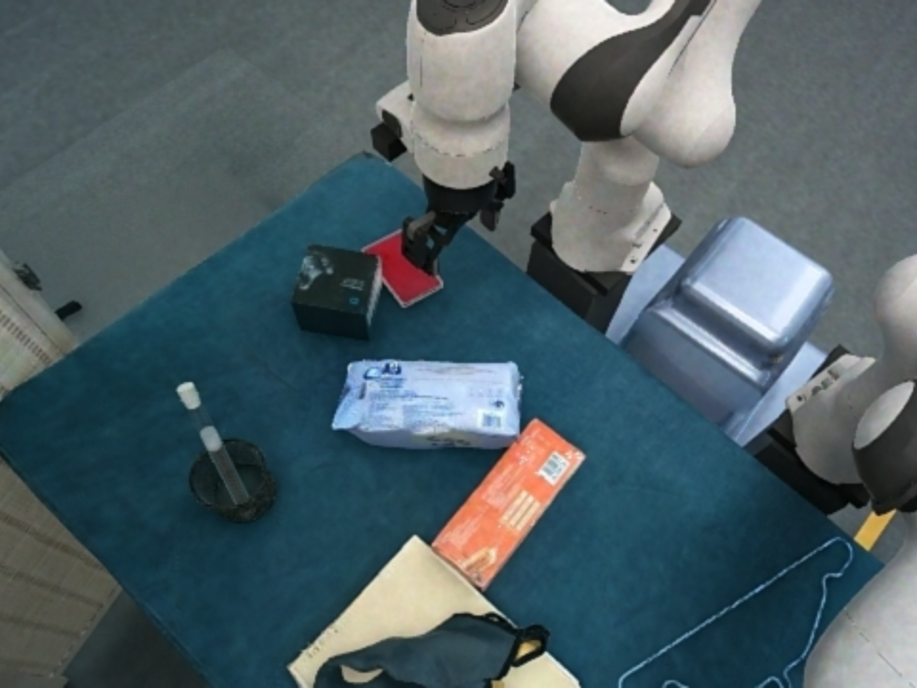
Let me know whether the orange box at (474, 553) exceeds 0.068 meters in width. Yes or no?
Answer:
yes
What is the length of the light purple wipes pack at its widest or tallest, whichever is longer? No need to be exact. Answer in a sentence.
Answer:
It measures roughly 0.24 meters.
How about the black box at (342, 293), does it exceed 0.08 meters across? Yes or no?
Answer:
yes
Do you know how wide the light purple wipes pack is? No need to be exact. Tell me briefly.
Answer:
About 0.12 meters across.
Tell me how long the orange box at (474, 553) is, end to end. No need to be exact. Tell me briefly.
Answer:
Best guess, 0.23 meters.
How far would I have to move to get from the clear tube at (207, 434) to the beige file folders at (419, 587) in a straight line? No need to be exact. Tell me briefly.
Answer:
Estimated: 0.33 meters.
